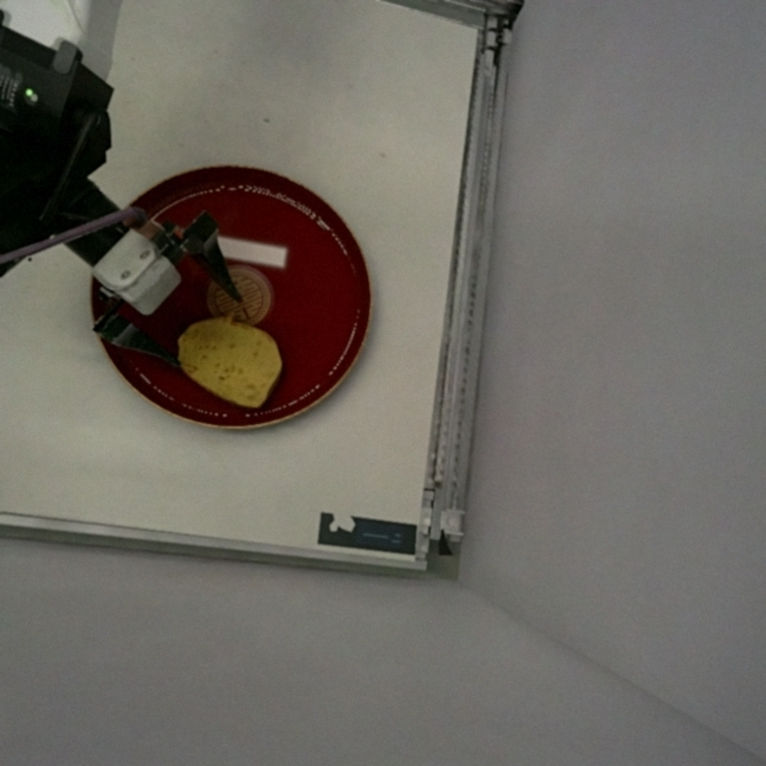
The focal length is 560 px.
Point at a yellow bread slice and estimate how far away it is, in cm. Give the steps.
Location: (250, 374)
Opposite edges: (185, 330), (276, 385)
Size in the image = sqrt((276 - 185)^2 + (385 - 330)^2) = 106 px
Real size ≈ 11.2 cm
Depth = focal length * real size / size in the image = 560 * 11.2 / 106 = 59.2 cm
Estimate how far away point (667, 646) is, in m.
0.336
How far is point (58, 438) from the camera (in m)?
0.585
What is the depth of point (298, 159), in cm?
68.3
